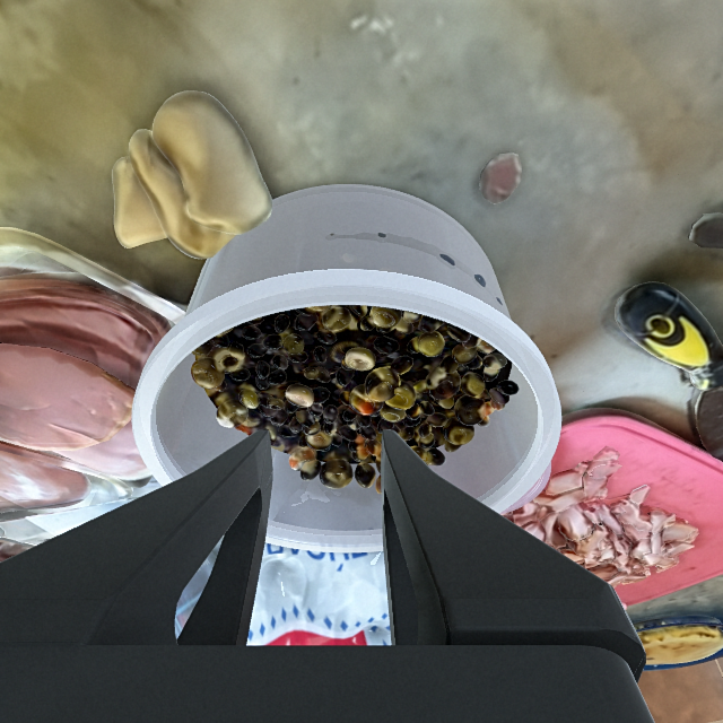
The distance of the spot at (472, 542) from the scraper at (694, 338) is about 0.30 m.
Seen from the camera, the scraper at (694, 338) lies at a depth of 0.30 m.
The depth of the spot at (313, 368) minus the depth of the spot at (101, 517) comes out to 0.20 m.
